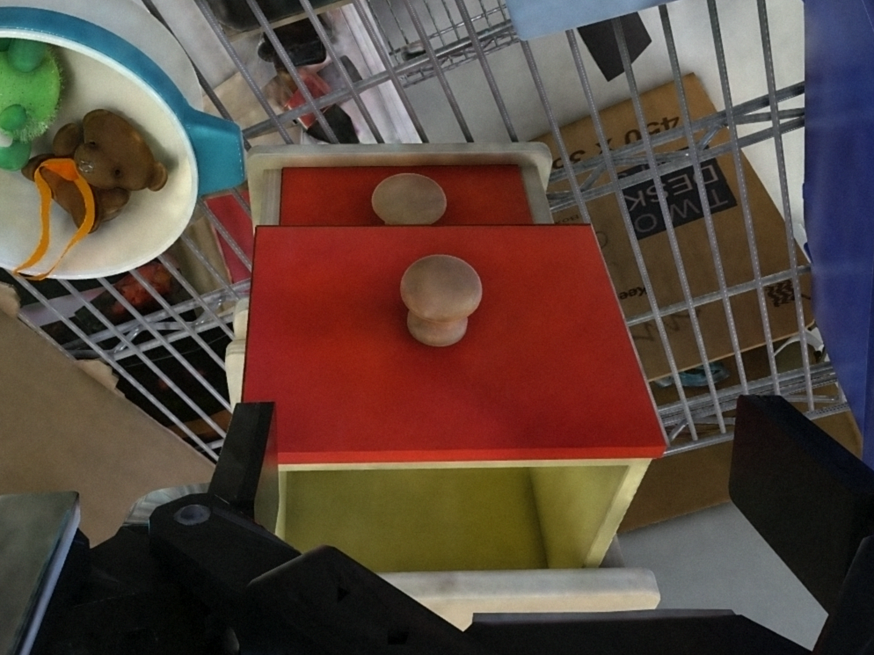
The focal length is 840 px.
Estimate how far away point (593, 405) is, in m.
0.236
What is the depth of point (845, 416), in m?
1.159
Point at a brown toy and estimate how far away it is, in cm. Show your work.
Location: (107, 169)
Opposite edges: (38, 154), (96, 230)
Span in the image = √((96 - 38)² + (230 - 154)²) = 96 px
Physical span ≈ 4.3 cm
Distance from the camera = focal length · physical span / span in the image = 840 · 4.3 / 96 = 37.6 cm
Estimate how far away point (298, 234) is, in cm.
28.4
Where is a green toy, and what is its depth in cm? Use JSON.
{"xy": [10, 78], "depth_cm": 35.0}
